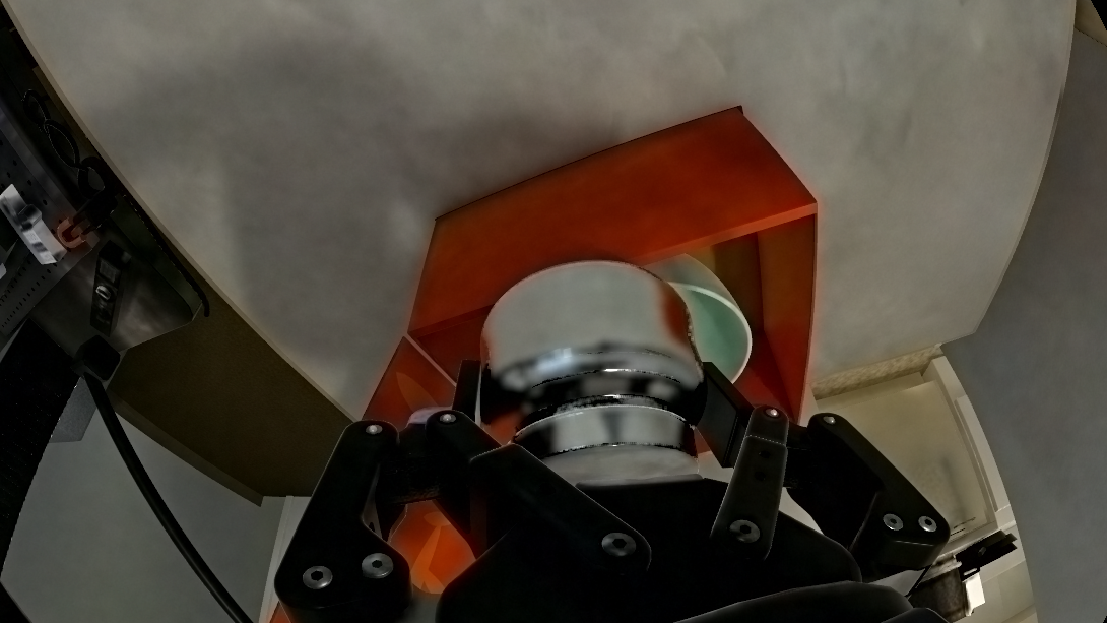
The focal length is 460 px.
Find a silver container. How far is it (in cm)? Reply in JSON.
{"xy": [610, 332], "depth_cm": 12.8}
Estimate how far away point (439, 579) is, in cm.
23.3
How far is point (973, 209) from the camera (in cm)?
23.3
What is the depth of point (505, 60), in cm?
21.1
